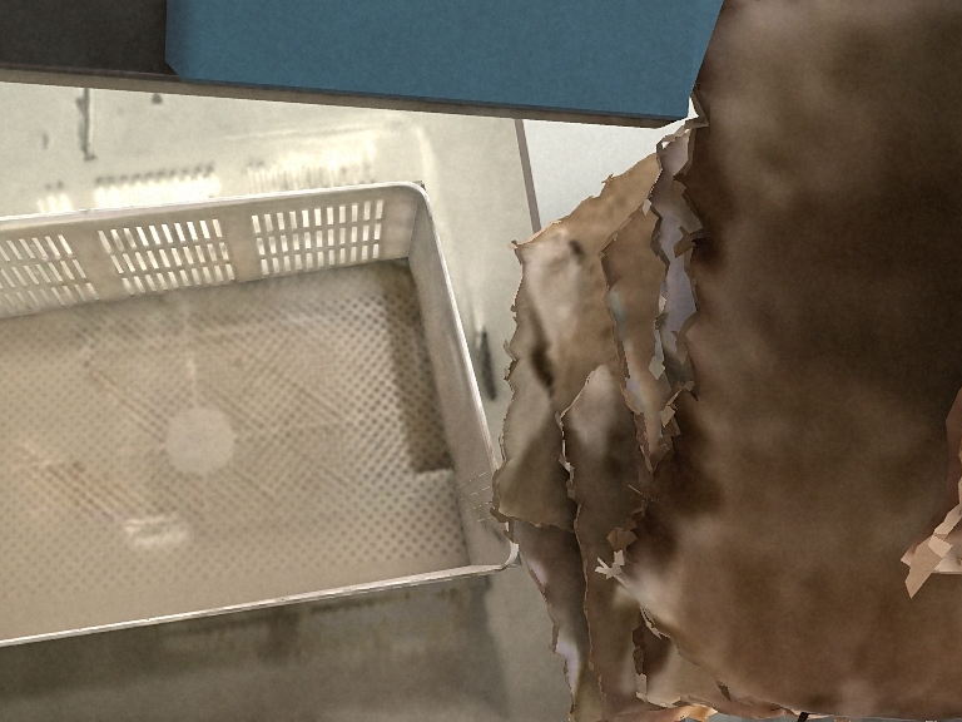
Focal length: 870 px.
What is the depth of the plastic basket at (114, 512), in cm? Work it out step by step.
True span ~ 45.1 cm
Edges: (119, 206), (181, 620)
Apparent span = sqrt((181 - 119)**2 + (620 - 206)**2) = 419 px
Distance from the camera = focal length * true span / apparent span = 870 * 45.1 / 419 = 93.6 cm
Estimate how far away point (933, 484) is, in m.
0.11
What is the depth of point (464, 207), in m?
1.12
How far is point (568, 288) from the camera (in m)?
0.25
